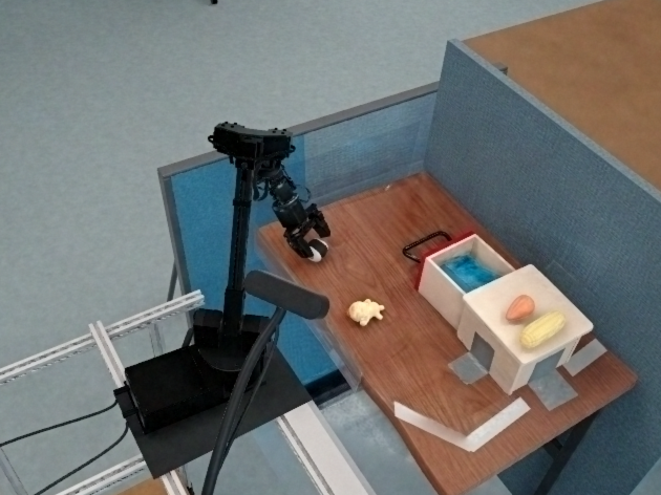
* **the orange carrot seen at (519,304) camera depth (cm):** 107
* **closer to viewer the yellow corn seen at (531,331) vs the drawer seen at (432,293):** yellow corn
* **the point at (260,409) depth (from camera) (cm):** 104
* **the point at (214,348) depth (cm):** 101
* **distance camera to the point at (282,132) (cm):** 93
